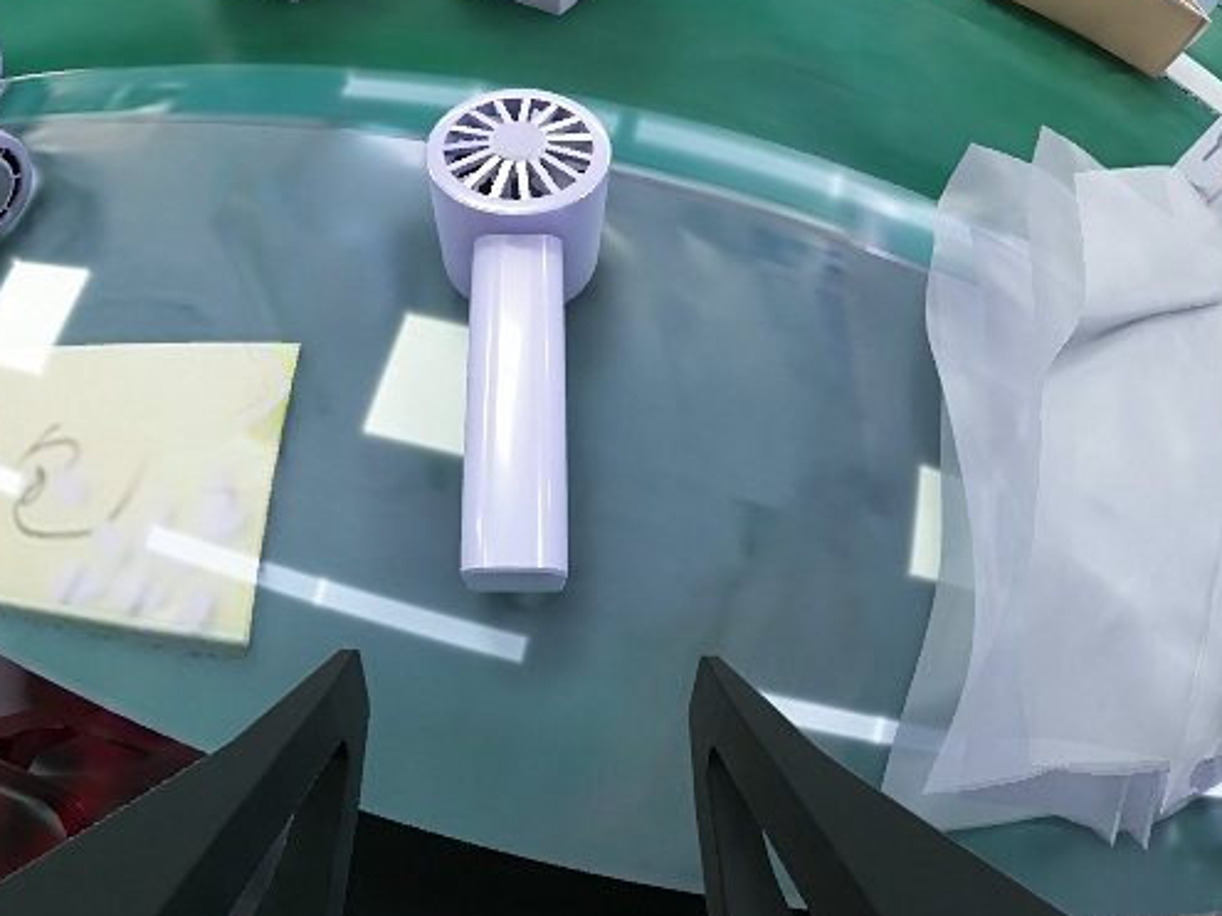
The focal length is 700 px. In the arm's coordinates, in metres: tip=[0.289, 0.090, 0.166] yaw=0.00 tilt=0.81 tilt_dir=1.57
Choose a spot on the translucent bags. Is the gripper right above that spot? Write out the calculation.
Translucent bags: at (1186, 445)
Going straight down, the gripper lands at: (530, 687)
Offset right in the picture ≈ 0.215 m
Offset up in the picture ≈ 0.065 m
Picture right, in the arm's axes = (cos(yaw), sin(yaw)) = (cos(0.00), sin(0.00)) = (1.000, 0.000)
Picture up, in the arm's axes = (-sin(yaw), cos(yaw)) = (0.000, 1.000)
Move = offset right · picture right + offset up · picture up = 0.215 · (1.000, 0.000) + 0.065 · (0.000, 1.000) = (0.215, 0.065) m
New position = tip + move = (0.289, 0.090) + (0.215, 0.065) = (0.504, 0.155) m
Length of the move = √(0.215² + 0.065²) = 0.225 m
Lined up (within 0.02 m)? 0.225 ≥ 0.02, so no
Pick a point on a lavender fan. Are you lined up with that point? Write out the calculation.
Lavender fan: at (532, 156)
Going straight down, the gripper lands at: (530, 687)
Offset right in the picture ≈ -0.002 m
Offset up in the picture ≈ 0.146 m
Picture right, in the arm's axes = (cos(yaw), sin(yaw)) = (cos(0.00), sin(0.00)) = (1.000, 0.000)
Picture up, in the arm's axes = (-sin(yaw), cos(yaw)) = (0.000, 1.000)
Move = offset right · picture right + offset up · picture up = -0.002 · (1.000, 0.000) + 0.146 · (0.000, 1.000) = (-0.002, 0.146) m
New position = tip + move = (0.289, 0.090) + (-0.002, 0.146) = (0.287, 0.236) m
Length of the move = √((-0.002)² + 0.146²) = 0.146 m
Lined up (within 0.02 m)? 0.146 ≥ 0.02, so no
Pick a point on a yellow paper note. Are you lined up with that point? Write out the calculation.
Yellow paper note: at (122, 443)
Going straight down, the gripper lands at: (530, 687)
Offset right in the picture ≈ -0.152 m
Offset up in the picture ≈ 0.078 m
Picture right, in the arm's axes = (cos(yaw), sin(yaw)) = (cos(0.00), sin(0.00)) = (1.000, 0.000)
Picture up, in the arm's axes = (-sin(yaw), cos(yaw)) = (0.000, 1.000)
Move = offset right · picture right + offset up · picture up = -0.152 · (1.000, 0.000) + 0.078 · (0.000, 1.000) = (-0.152, 0.078) m
New position = tip + move = (0.289, 0.090) + (-0.152, 0.078) = (0.137, 0.168) m
Length of the move = √((-0.152)² + 0.078²) = 0.171 m
Lined up (within 0.02 m)? 0.171 ≥ 0.02, so no
